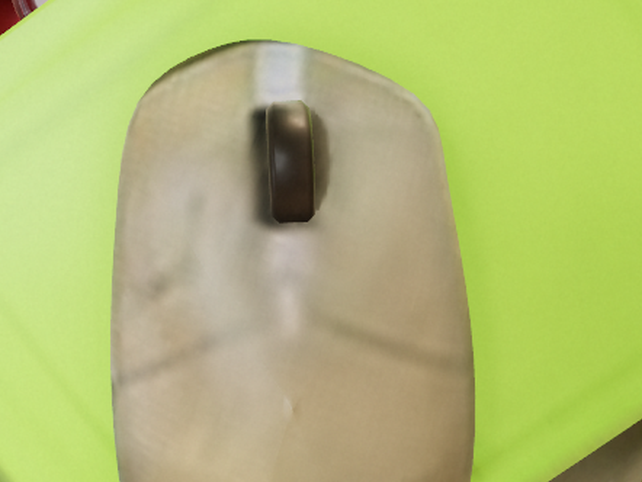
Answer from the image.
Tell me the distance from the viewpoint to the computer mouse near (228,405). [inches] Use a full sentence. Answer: In this image, the depth of the computer mouse near (228,405) is roughly 4.1 in.
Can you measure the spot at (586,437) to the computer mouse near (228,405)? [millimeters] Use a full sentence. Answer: In the real scene, the spot at (586,437) and the computer mouse near (228,405) are separated by 81 mm, point to point.
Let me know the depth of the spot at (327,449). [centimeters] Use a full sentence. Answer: The spot at (327,449) has a depth from the camera of 10.6 cm.
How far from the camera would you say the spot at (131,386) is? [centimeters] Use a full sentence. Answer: From where the picture was taken, the spot at (131,386) is about 11.2 cm away.
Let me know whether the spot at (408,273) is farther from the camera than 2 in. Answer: Yes
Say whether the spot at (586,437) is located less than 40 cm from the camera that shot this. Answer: Yes
